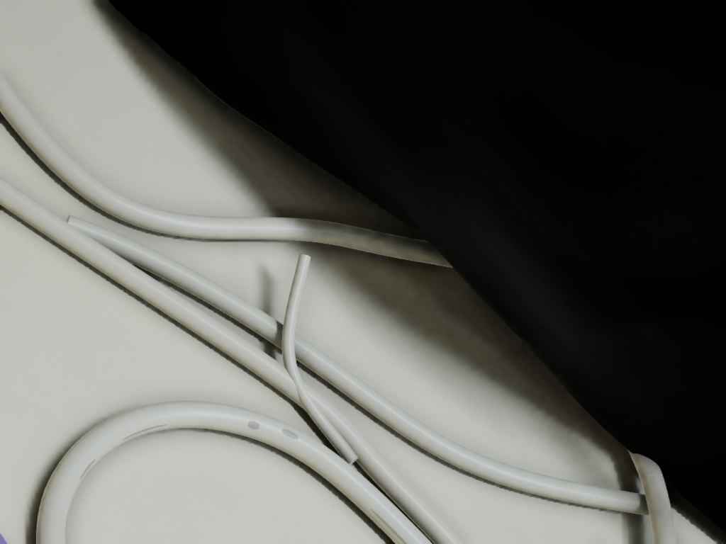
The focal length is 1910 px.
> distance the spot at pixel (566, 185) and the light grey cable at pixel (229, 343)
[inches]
They're about 4.7 inches apart.
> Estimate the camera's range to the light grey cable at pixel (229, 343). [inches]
That's 23.4 inches.
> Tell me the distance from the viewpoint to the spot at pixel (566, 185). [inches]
About 21.7 inches.
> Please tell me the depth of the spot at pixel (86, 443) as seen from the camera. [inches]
Estimated at 21.7 inches.
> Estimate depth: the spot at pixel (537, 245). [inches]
The depth is 22.7 inches.
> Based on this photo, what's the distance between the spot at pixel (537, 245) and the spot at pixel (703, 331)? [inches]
I get 2.2 inches.
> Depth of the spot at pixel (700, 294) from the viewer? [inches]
About 21.8 inches.
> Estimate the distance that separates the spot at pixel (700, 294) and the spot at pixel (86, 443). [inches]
About 7.2 inches, straight-line.
